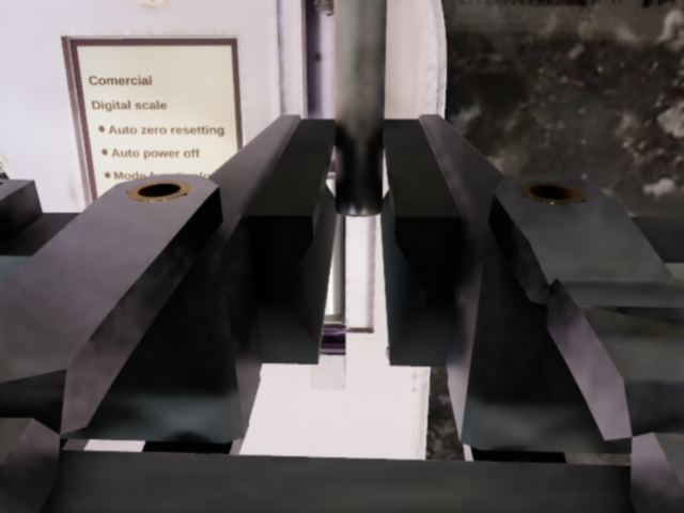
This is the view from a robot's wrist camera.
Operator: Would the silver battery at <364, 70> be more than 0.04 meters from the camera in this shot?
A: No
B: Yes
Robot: B: Yes
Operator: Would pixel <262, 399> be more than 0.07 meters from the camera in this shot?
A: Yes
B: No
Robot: A: Yes
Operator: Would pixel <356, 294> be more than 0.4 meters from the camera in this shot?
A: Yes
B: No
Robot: B: No
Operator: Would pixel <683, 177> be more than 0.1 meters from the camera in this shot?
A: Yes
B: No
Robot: A: Yes
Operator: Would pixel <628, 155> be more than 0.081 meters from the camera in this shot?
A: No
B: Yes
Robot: B: Yes
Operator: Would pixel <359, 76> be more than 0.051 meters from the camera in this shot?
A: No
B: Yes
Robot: B: Yes
